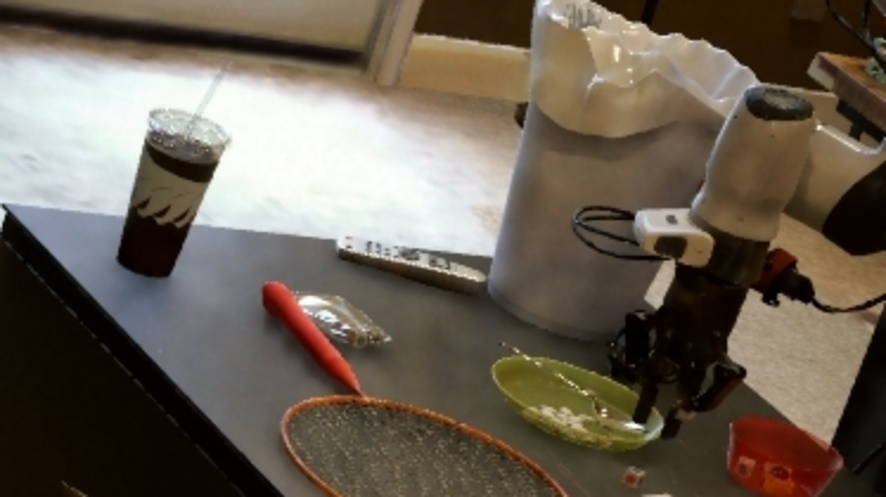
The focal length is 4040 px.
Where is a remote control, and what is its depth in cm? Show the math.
Pixel: (444, 275)
Endpoints: (336, 242), (485, 287)
Size in pixels = sqrt((485 - 336)**2 + (287 - 242)**2) = 156 px
Actual size ~ 16.7 cm
Depth = focal length * actual size / size in pixels = 4040 * 16.7 / 156 = 432.5 cm
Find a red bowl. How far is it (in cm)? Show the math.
Pixel: (768, 457)
Endpoints: (729, 444), (830, 478)
Size in pixels = sqrt((830 - 729)**2 + (478 - 444)**2) = 107 px
Actual size ~ 10.7 cm
Depth = focal length * actual size / size in pixels = 4040 * 10.7 / 107 = 404.0 cm
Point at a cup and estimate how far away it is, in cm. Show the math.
Pixel: (169, 171)
Endpoints: (130, 197), (193, 219)
Size in pixels = sqrt((193 - 130)**2 + (219 - 197)**2) = 67 px
Actual size ~ 6.8 cm
Depth = focal length * actual size / size in pixels = 4040 * 6.8 / 67 = 410.0 cm
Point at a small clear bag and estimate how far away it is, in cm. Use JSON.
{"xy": [332, 315], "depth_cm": 412.4}
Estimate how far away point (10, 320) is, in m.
4.152
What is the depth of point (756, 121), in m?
3.823
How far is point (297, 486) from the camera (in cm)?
372.6
